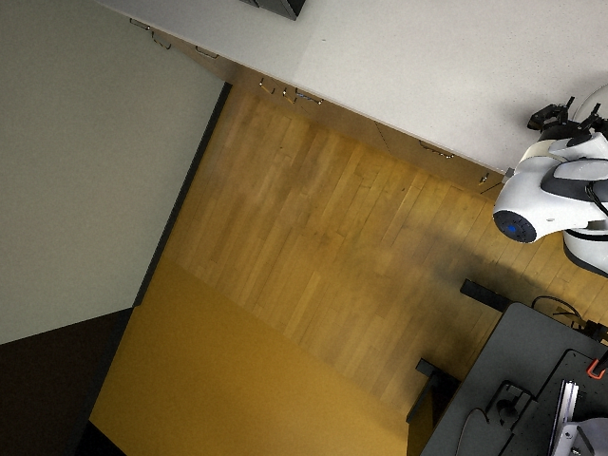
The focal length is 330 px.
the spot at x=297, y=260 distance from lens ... 1.88 m
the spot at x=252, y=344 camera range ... 1.99 m
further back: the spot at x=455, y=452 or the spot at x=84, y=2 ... the spot at x=84, y=2
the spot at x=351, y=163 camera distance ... 1.76 m
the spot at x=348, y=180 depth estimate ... 1.77 m
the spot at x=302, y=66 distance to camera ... 0.94 m
